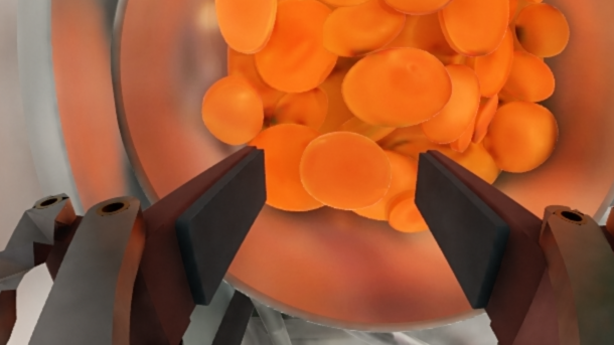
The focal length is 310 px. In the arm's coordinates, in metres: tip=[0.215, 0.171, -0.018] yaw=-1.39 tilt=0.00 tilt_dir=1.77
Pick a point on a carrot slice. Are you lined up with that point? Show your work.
Carrot slice: at (326, 167)
Spot straight below the gripper: (341, 162)
Error right in the image ≈ -0.007 m
Error up in the image ≈ -0.003 m
Image right, in the arm's axes = (cos(yaw), sin(yaw)) = (cos(-1.39), sin(-1.39)) = (0.180, -0.984)
Image up, in the arm's axes = (-sin(yaw), cos(yaw)) = (0.984, 0.180)
Move = error right · image right + error up · image up = -0.007 · (0.180, -0.984) + (-0.003) · (0.984, 0.180) = (-0.004, 0.006) m
New position = tip + move = (0.215, 0.171) + (-0.004, 0.006) = (0.211, 0.177) m
Distance to move = √((-0.004)² + 0.006²) = 0.007 m
Lined up (within 0.02 m)? 0.007 < 0.02, so yes
